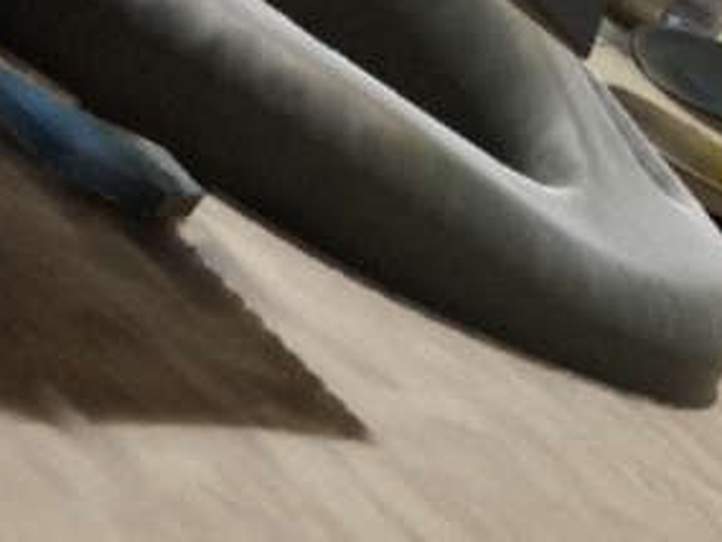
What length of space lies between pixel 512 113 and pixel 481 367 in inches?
4.80

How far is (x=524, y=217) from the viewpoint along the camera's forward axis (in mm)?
699

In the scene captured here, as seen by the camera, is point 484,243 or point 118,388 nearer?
point 118,388

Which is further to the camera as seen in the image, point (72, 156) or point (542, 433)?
point (542, 433)

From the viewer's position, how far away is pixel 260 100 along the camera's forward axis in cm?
65.1

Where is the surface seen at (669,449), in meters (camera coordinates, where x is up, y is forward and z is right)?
(-0.039, 0.726, 0.067)

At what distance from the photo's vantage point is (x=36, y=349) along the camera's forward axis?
1.585 feet

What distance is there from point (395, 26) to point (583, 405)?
119mm

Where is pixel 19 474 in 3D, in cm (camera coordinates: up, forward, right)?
(-2.6, 42.9, -4.4)

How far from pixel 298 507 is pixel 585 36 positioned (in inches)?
4.62

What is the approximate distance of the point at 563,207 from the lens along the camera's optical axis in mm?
733

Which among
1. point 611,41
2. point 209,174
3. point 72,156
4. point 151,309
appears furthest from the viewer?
point 611,41

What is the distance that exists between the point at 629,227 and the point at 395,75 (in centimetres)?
6.6

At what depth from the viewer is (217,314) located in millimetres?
571

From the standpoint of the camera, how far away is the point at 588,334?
724mm

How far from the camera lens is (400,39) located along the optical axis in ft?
2.561

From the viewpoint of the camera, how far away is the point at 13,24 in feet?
2.104

